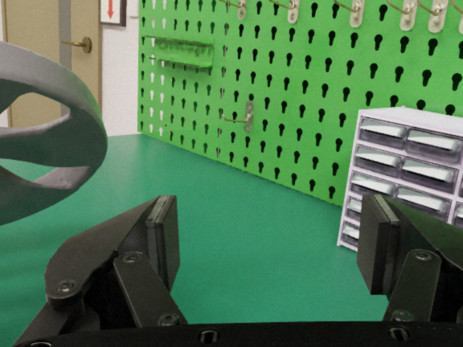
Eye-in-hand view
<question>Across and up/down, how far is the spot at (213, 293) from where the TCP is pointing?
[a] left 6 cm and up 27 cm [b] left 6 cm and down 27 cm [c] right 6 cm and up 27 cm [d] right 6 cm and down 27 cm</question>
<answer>b</answer>
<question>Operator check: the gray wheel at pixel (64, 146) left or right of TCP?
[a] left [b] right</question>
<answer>a</answer>
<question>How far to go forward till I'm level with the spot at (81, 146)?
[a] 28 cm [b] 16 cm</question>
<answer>a</answer>
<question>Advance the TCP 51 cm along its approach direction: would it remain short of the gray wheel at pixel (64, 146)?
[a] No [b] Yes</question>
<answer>a</answer>
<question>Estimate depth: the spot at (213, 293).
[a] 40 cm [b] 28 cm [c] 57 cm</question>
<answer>c</answer>
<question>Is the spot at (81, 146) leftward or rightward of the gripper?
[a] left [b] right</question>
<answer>a</answer>
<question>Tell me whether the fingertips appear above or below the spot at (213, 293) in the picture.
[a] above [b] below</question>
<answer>a</answer>
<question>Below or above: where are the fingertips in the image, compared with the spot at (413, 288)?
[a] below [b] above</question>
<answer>b</answer>
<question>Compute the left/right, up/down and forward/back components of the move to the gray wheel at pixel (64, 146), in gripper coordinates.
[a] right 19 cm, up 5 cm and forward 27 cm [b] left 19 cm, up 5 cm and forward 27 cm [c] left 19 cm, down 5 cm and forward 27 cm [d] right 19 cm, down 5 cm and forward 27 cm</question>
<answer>c</answer>
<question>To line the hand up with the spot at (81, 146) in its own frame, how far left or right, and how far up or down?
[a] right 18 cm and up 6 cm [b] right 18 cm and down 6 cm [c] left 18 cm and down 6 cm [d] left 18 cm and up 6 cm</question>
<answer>c</answer>
